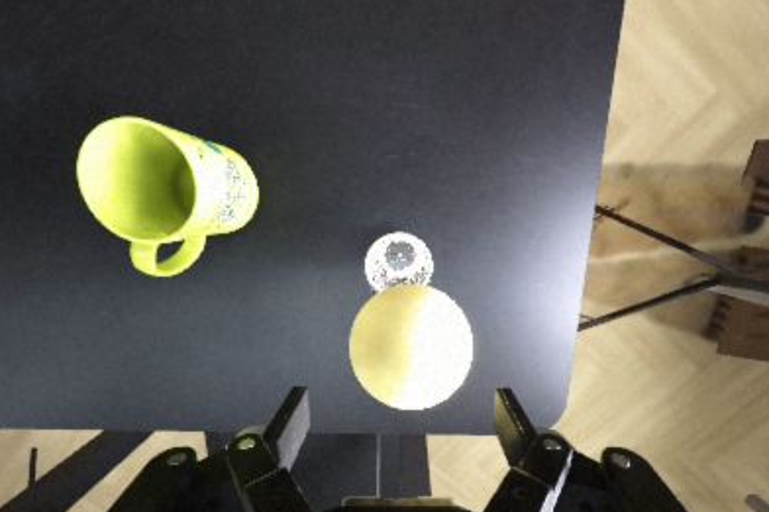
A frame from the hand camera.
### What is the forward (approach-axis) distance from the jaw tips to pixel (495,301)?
0.180 m

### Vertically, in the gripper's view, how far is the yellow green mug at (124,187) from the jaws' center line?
0.108 m up

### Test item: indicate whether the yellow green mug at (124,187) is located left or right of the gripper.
left

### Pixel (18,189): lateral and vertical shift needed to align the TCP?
0.385 m left; 0.110 m up

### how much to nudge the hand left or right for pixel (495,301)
0.100 m right

